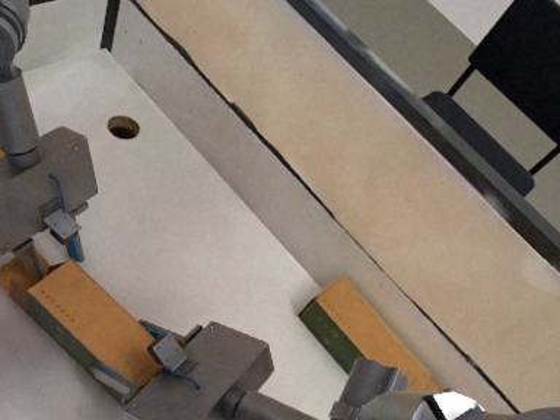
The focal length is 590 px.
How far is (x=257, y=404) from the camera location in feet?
1.863

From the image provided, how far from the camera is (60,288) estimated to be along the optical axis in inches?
27.45

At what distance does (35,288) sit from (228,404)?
27.7cm

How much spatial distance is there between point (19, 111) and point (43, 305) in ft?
0.735

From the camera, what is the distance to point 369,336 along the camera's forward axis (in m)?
0.820

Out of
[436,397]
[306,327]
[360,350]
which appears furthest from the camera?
[306,327]

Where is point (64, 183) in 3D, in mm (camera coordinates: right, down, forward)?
(-252, -31, 690)

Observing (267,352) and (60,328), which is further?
(60,328)

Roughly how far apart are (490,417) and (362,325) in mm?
477

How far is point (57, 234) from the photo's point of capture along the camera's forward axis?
0.677 meters

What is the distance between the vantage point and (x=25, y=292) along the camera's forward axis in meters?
0.687

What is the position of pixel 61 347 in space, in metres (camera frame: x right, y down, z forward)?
(-0.269, 0.170, 0.719)

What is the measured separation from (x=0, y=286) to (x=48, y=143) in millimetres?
198

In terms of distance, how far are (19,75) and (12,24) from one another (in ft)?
0.158

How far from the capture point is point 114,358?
0.673 metres

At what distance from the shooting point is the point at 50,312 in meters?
0.676

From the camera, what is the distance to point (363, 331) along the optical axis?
82.1cm

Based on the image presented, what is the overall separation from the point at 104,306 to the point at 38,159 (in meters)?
0.188

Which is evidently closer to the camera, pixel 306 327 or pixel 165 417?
pixel 165 417

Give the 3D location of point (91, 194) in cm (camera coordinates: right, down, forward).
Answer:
(-23.6, -1.8, 73.4)

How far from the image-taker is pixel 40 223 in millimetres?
681

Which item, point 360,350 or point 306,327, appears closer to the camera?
point 360,350

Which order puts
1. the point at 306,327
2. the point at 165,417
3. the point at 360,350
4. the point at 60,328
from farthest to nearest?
the point at 306,327 → the point at 360,350 → the point at 60,328 → the point at 165,417
